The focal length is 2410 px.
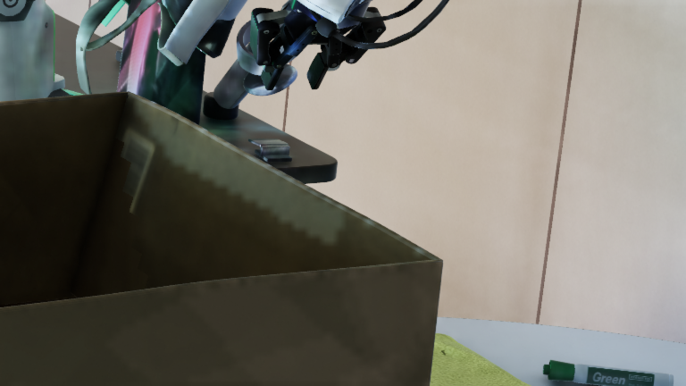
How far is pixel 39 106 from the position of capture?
2001 mm

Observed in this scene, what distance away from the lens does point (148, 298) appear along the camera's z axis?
5.130ft

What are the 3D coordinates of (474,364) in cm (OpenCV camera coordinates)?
(12.3, 15.9, 224.0)

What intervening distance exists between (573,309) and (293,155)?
1.708 meters

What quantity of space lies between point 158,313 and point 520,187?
2.693 metres

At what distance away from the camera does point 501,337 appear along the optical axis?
2336 mm

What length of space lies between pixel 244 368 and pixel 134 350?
88mm

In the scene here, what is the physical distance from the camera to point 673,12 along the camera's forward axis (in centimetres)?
385.1

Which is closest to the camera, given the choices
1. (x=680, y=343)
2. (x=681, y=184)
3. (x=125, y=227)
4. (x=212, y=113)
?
(x=125, y=227)

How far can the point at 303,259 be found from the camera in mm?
1811

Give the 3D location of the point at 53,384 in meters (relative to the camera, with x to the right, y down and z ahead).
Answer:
(-0.186, 0.123, 1.540)

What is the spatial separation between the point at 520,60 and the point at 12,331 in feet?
9.051

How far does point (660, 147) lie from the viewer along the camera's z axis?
390.1cm

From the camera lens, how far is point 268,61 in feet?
7.739

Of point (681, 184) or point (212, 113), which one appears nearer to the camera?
point (212, 113)

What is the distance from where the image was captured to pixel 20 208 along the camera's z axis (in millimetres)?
2016

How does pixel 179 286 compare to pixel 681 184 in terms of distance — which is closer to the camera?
pixel 179 286
